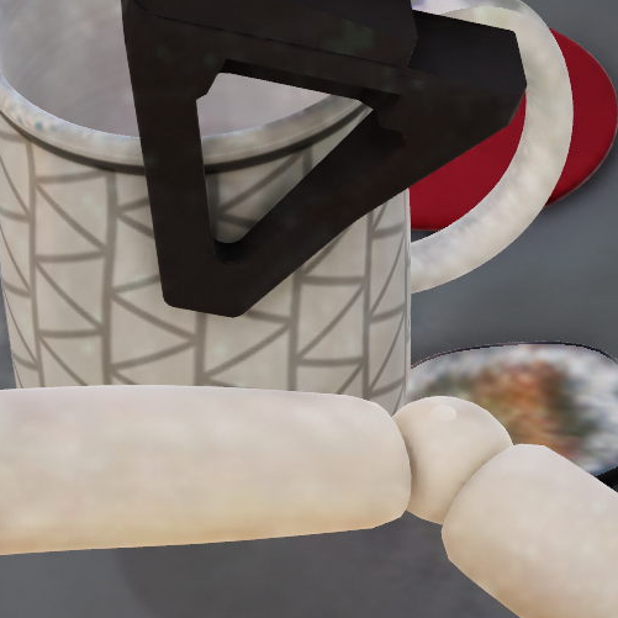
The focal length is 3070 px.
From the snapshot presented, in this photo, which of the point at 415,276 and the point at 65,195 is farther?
the point at 415,276

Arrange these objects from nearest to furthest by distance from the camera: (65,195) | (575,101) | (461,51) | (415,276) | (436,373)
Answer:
1. (461,51)
2. (65,195)
3. (415,276)
4. (436,373)
5. (575,101)

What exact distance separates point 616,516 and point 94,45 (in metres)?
0.321

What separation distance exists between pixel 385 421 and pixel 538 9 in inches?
19.36

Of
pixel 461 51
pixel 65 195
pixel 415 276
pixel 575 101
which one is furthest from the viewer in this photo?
pixel 575 101

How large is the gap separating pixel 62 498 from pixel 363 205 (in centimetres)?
24.7

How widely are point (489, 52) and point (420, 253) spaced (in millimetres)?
119

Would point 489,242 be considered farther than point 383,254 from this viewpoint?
Yes

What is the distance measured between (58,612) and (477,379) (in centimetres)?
10.8

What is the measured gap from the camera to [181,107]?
0.502 m

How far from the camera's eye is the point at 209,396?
0.964ft

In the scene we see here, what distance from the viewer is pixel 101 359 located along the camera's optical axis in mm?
567

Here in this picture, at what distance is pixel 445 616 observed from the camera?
0.623 meters

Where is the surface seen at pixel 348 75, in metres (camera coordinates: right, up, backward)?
(0.006, 0.037, -0.493)

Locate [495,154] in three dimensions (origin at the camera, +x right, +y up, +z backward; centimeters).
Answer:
(4.4, 3.7, -73.0)

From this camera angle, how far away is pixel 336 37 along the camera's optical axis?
19.23 inches

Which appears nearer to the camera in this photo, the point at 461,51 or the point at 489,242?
the point at 461,51

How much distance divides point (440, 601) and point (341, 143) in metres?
0.134

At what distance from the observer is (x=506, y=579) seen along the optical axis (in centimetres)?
29.5

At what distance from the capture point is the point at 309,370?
0.569 m

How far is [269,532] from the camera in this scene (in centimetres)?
29.6

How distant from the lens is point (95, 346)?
0.565 meters

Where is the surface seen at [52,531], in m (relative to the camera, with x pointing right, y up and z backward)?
(-0.024, -0.021, -0.286)
